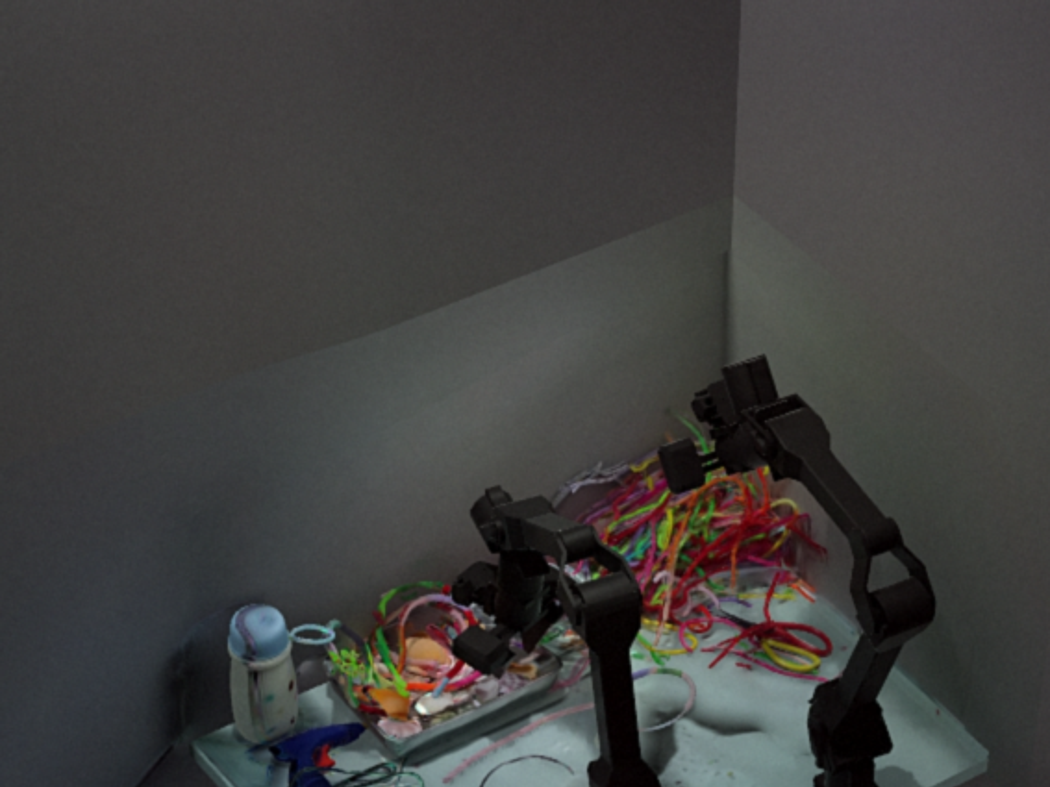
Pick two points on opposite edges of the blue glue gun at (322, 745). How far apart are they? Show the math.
True size ≈ 10.6 cm
Edge pixels: (282, 760), (362, 732)
Apparent size = √((362 - 282)² + (760 - 732)²) = 85 px
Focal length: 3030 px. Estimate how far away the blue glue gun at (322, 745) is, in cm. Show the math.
Distance = focal length × true size / apparent size = 3030 × 10.6 / 85 = 377.9 cm
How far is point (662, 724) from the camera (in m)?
3.813
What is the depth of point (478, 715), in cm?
380.2
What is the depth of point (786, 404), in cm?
358.6
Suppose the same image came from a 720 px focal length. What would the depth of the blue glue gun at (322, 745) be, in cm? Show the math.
Distance = focal length × true size / apparent size = 720 × 10.6 / 85 = 89.8 cm
